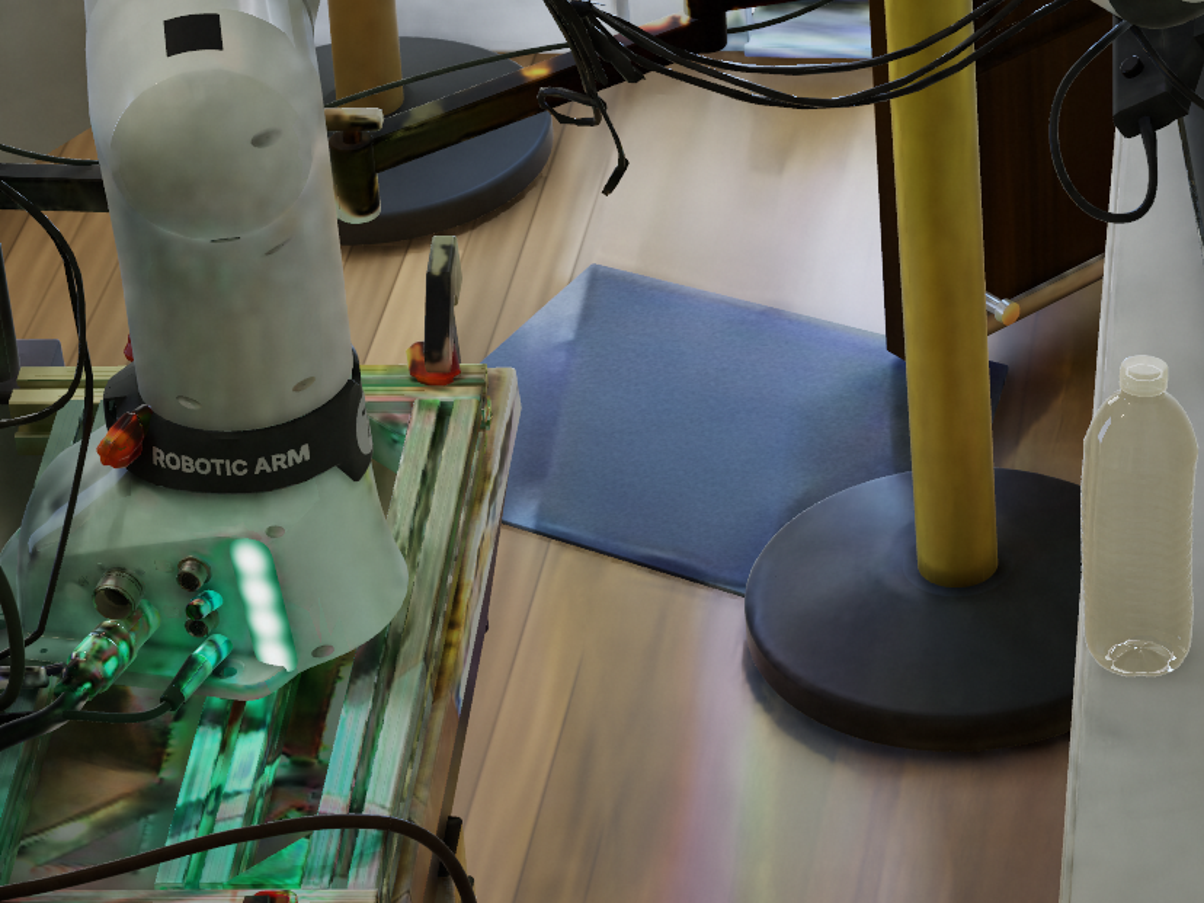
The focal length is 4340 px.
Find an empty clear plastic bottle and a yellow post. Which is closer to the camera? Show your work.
Empty clear plastic bottle: pixel (1118, 502), depth ≈ 243.0 cm
Yellow post: pixel (956, 617), depth ≈ 351.4 cm
Depths: 243.0 < 351.4
Answer: empty clear plastic bottle
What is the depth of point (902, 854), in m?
3.36
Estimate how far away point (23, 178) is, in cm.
247.2
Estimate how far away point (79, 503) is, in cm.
223.8
